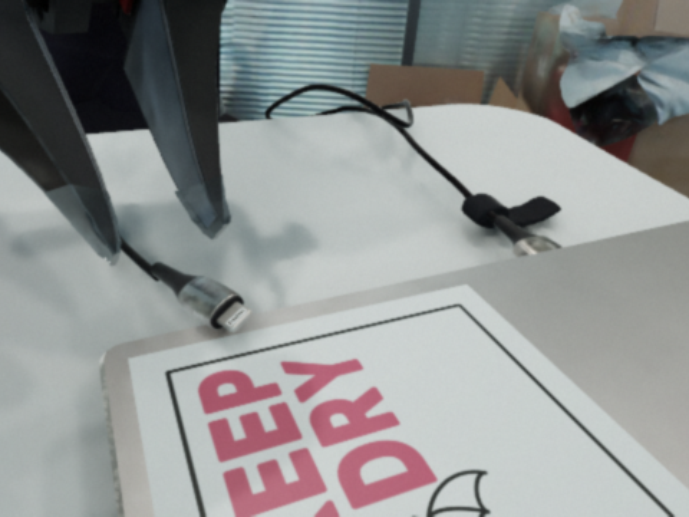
Verify: the charging plug at (x=216, y=310) has smaller depth from the camera than the black charging cable at (x=541, y=211).
Answer: Yes
Please tell me the depth of the spot at pixel (x=415, y=305) as seen from the camera.
Answer: 14.7cm
please estimate depth for the spot at pixel (x=148, y=368)
Answer: 12.1cm
Give the 3D distance separating the spot at pixel (x=415, y=305) and the spot at pixel (x=214, y=352).
Answer: 5.3cm
What distance separates the spot at pixel (x=214, y=352) from the camera?
Answer: 12.7cm
